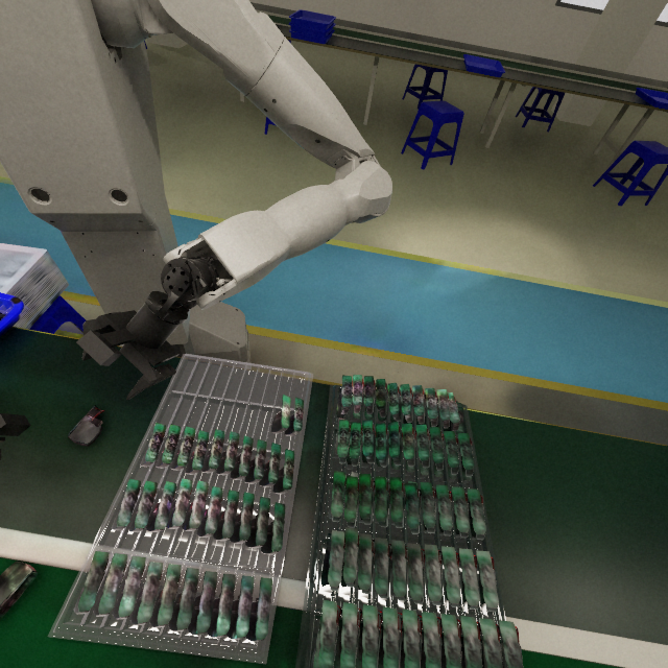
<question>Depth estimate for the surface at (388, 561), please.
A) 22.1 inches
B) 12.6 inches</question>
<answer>A</answer>
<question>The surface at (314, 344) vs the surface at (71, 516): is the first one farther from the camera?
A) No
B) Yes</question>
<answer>B</answer>
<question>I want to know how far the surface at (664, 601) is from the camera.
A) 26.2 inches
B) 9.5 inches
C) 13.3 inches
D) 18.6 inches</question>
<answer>A</answer>
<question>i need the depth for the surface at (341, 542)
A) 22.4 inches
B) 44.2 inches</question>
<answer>A</answer>
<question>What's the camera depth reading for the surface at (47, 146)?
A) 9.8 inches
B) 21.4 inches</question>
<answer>B</answer>
